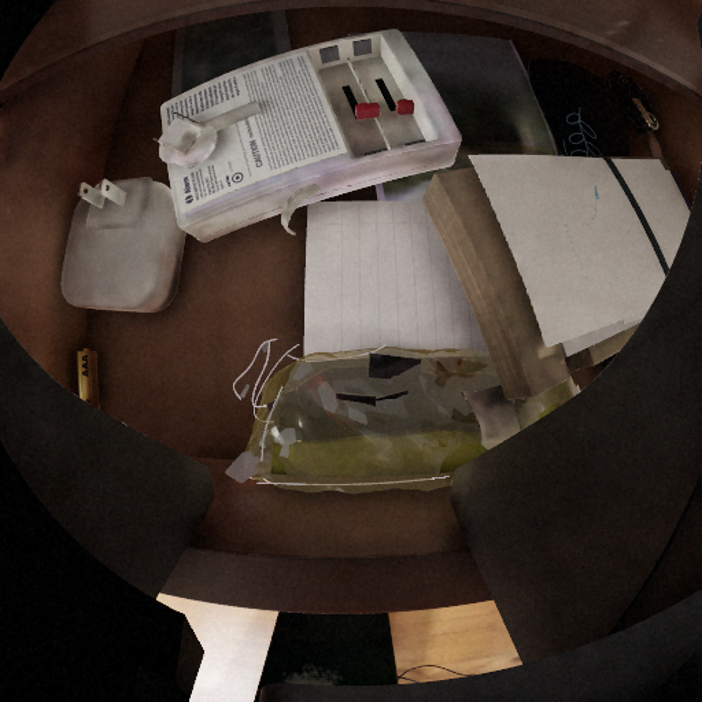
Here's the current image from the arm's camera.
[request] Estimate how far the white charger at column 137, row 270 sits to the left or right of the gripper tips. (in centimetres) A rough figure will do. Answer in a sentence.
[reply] Laterally, the white charger at column 137, row 270 lies away from the gripper tips by 8 cm left.
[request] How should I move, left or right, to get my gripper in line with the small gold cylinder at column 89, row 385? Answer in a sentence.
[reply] To grasp the small gold cylinder at column 89, row 385, the jaws have to slide left.
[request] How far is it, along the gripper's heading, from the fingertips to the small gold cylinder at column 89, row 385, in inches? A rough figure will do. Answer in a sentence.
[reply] Looking down the gripper's axis, the fingertips are behind the small gold cylinder at column 89, row 385 by 2 in.
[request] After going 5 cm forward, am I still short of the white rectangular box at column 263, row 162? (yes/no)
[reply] no
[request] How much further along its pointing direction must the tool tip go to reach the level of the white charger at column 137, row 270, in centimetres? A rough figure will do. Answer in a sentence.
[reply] The white charger at column 137, row 270 lies ahead of the gripper tips, along the gripper axis, by 5 cm.
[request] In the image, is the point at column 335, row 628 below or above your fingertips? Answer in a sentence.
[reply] In the image, the point at column 335, row 628 is below the fingertips.
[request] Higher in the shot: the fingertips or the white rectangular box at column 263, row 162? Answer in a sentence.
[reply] The white rectangular box at column 263, row 162 is higher in the shot.
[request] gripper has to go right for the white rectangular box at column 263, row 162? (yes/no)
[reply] no
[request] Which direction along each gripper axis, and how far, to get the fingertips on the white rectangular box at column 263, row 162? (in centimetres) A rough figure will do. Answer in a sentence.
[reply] The TCP reaches the white rectangular box at column 263, row 162 after a tool-frame translation of 2 cm left, 10 cm up and 4 cm forward.
